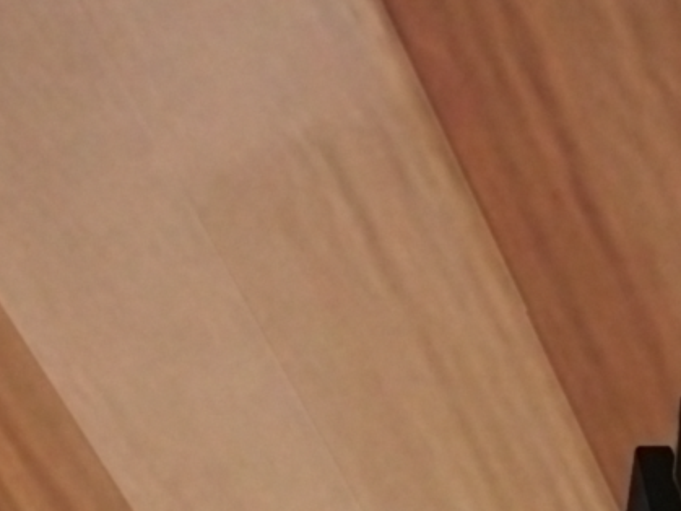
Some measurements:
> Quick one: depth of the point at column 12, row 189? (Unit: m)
Around 0.233 m
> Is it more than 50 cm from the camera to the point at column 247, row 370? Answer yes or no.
No
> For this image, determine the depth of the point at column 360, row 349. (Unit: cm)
Around 24.8 cm
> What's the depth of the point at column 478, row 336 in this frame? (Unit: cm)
Around 24.8 cm
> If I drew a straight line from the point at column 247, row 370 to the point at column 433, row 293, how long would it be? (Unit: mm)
Around 26 mm
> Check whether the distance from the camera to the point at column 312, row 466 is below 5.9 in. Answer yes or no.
No
